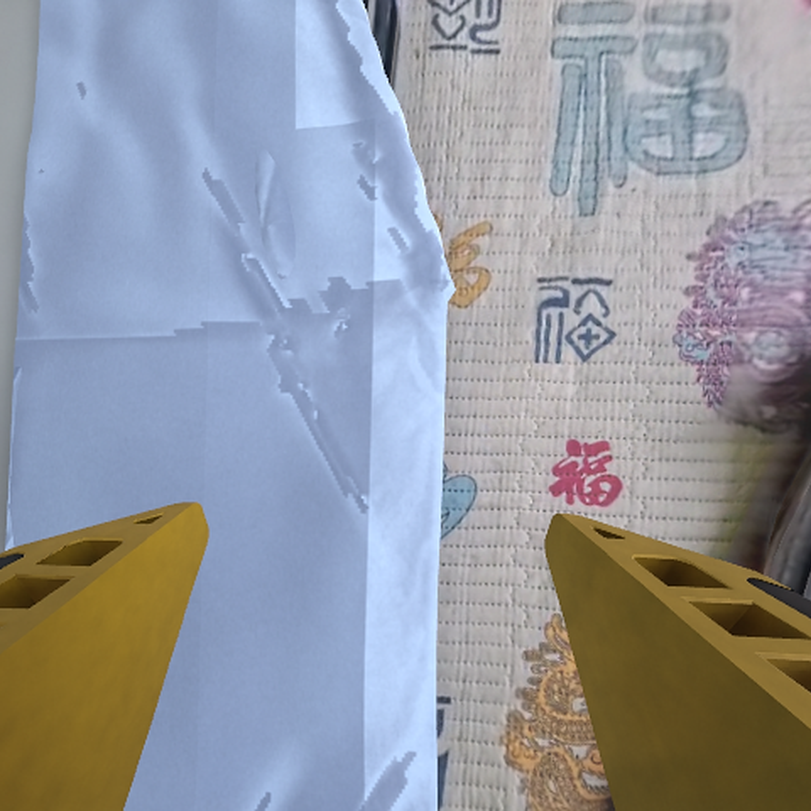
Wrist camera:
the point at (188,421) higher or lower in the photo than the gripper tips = higher
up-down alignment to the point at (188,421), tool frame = 33 millimeters down
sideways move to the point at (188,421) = 114 millimeters to the left
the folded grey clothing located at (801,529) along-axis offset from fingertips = 73 millimeters
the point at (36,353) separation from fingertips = 260 millimeters
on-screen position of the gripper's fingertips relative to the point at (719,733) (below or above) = above
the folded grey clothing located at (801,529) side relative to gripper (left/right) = right
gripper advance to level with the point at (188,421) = 99 millimeters
